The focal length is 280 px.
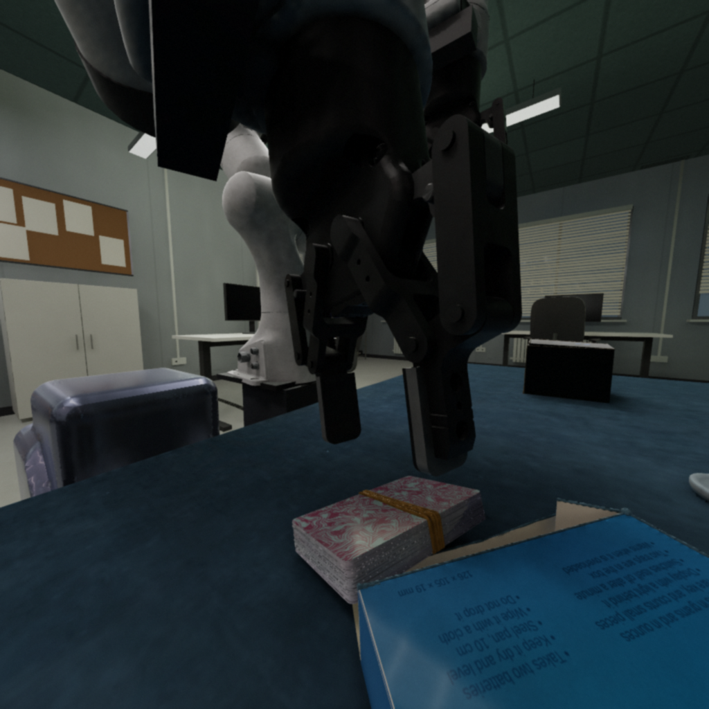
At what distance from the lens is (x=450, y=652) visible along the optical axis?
7.9 centimetres

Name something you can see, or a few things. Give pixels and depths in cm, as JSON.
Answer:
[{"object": "black box", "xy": [582, 376], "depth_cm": 44.6}]

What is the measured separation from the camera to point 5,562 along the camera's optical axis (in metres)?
0.14

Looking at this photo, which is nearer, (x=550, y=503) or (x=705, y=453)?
(x=550, y=503)

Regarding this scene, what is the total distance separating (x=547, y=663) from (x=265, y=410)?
540 millimetres

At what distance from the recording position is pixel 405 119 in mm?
107

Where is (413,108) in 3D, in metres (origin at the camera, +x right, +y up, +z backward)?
(0.024, 0.098, -0.112)

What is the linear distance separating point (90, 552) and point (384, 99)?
256 millimetres

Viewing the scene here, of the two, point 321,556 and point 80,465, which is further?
point 80,465

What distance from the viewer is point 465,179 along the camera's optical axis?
0.244ft

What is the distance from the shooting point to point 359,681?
3.82 inches

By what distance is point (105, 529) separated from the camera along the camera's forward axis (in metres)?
0.17

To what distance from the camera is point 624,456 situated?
261mm

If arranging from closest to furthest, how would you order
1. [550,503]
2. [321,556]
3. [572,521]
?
[321,556] < [572,521] < [550,503]

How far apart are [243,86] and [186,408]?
447mm

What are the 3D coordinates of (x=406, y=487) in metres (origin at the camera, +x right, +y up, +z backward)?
(0.033, -0.084, -0.178)

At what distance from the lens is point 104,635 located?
0.11 metres

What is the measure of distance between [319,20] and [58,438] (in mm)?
481
